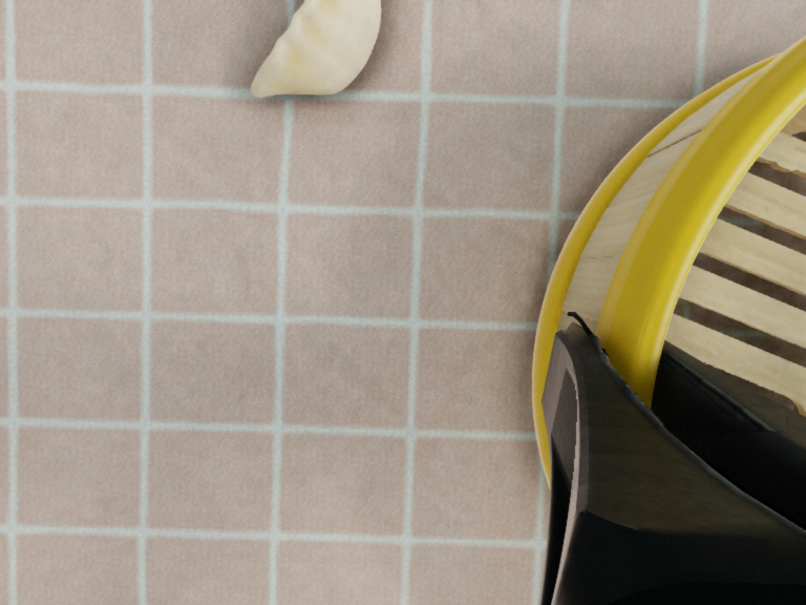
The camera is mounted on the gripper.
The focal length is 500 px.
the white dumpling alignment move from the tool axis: left: 0.07 meters; up: 0.06 meters
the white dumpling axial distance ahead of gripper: 0.07 meters
